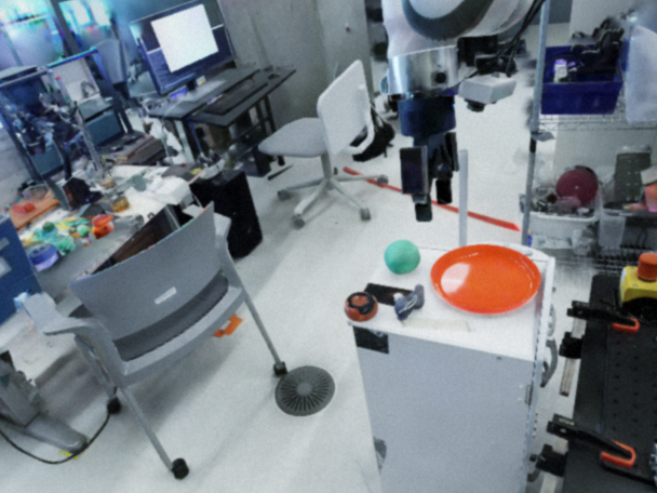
<question>distance camera the dark grey plushie at pixel (403, 307)
No need to be exact.</question>
<answer>About 79 cm</answer>
<question>distance camera the brown toy doughnut at pixel (367, 307)
No need to be exact.</question>
<answer>About 81 cm</answer>
<question>distance camera the yellow stop box at pixel (646, 281)
No need to be exact.</question>
<answer>About 86 cm</answer>
<question>distance camera the orange plate at pixel (481, 269)
No need to be exact.</question>
<answer>About 88 cm</answer>
<question>distance camera the green rounded toy at pixel (402, 256)
No need to be exact.</question>
<answer>About 88 cm</answer>
<question>distance camera the surface at (244, 360)
No need to be exact.</question>
<answer>About 192 cm</answer>
<question>The surface at (629, 480): less than 90 cm from camera? (yes/no)</question>
<answer>Yes</answer>
